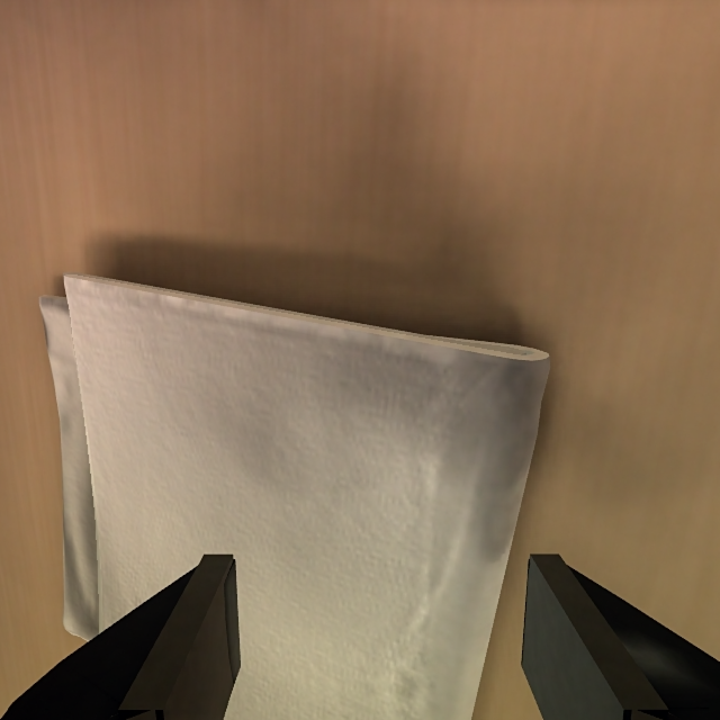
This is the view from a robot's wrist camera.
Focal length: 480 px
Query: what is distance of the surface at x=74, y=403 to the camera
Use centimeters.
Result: 17.4
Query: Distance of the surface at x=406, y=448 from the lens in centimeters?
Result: 11.9
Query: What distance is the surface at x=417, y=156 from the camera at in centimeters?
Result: 12.5
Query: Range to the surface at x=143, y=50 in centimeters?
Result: 14.4
